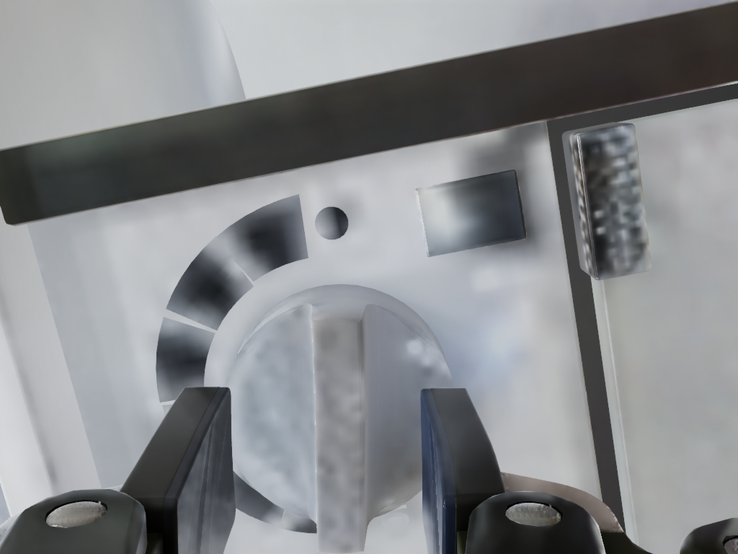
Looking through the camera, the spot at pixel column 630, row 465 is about 5.8 in away.
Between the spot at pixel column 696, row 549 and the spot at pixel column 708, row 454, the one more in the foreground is the spot at pixel column 696, row 549.
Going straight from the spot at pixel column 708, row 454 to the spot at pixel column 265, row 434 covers 3.3 in.
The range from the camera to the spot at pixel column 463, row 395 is 4.3 in.
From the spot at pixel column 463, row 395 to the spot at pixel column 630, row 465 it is 2.2 in.
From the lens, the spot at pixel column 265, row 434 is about 5.2 in away.
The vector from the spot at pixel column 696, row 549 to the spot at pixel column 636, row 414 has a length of 3.3 in.
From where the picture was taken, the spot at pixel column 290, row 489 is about 5.3 in away.
